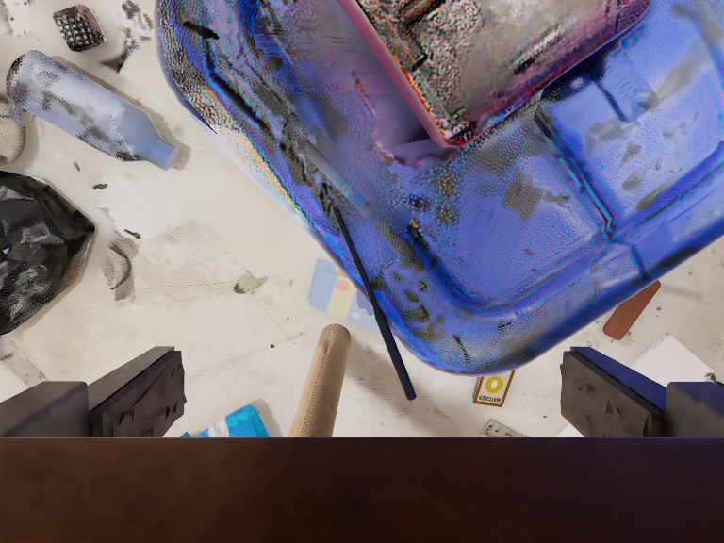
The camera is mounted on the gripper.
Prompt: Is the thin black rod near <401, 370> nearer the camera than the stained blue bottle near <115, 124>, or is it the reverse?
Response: the thin black rod

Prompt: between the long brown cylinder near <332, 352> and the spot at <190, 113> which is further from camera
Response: the long brown cylinder near <332, 352>

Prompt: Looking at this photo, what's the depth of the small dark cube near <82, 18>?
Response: approx. 553mm

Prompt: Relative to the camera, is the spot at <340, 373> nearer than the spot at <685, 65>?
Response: no

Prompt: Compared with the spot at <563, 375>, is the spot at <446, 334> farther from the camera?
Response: yes

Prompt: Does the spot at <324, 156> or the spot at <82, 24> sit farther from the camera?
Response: the spot at <82, 24>

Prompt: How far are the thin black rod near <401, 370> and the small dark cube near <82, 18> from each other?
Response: approx. 510mm

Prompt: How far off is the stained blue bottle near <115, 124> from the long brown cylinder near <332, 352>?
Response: approx. 312mm

